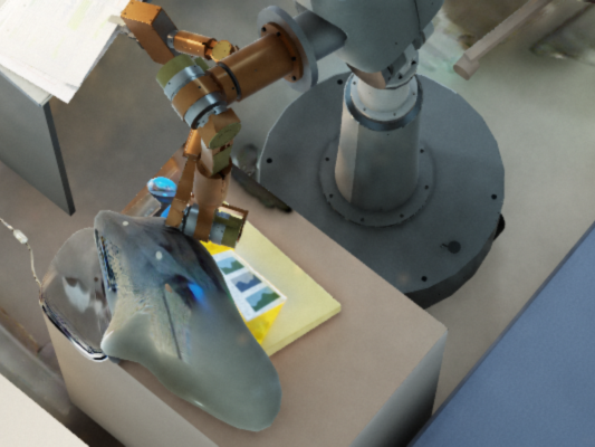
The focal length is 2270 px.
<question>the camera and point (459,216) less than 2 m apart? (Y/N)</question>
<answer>N.</answer>
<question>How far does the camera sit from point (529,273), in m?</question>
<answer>5.28 m.</answer>
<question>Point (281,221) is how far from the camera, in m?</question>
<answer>4.59 m.</answer>
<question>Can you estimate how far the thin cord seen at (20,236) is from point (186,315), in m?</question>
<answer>0.61 m.</answer>
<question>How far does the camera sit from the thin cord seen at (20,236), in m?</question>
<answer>4.76 m.</answer>
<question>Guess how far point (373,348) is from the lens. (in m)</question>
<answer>4.49 m.</answer>
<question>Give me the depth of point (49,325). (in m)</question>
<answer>4.65 m.</answer>
